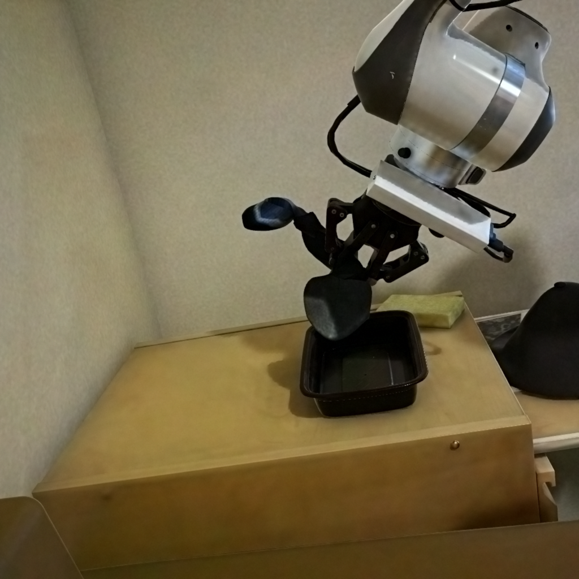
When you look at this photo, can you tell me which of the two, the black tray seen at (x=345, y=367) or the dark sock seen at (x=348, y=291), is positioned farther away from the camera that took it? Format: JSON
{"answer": "black tray"}
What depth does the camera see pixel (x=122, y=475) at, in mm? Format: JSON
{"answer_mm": 766}
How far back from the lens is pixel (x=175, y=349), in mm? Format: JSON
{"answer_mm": 1085}
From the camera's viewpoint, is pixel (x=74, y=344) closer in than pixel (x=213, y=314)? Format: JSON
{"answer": true}
